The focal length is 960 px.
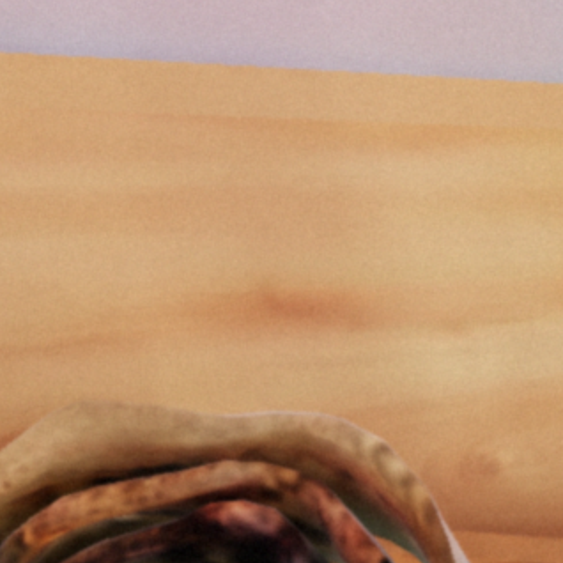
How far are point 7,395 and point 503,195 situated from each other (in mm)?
202

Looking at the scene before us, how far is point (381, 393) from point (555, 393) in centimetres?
7.0

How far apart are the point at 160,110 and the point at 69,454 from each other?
0.210 m

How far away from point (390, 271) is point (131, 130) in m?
0.101

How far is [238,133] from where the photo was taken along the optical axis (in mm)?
333

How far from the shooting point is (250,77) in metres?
0.344

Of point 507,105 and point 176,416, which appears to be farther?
point 507,105

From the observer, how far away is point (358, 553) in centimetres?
11.7

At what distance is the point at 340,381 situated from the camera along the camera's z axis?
12.38 inches

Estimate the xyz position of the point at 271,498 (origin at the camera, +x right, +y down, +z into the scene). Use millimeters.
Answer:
(-1, 29, 128)

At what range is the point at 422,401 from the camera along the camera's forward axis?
1.065 feet

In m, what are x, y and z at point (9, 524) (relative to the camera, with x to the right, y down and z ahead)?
(-0.041, 0.037, 0.141)

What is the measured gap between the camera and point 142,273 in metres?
0.299

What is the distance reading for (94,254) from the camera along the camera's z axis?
11.62 inches

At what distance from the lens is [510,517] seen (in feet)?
1.057

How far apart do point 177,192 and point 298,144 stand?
0.051 meters

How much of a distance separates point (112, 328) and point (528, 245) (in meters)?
0.166

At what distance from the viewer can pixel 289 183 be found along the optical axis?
13.17 inches

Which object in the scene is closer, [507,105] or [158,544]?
[158,544]

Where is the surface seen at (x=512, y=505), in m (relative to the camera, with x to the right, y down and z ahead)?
(0.077, 0.075, 0.324)
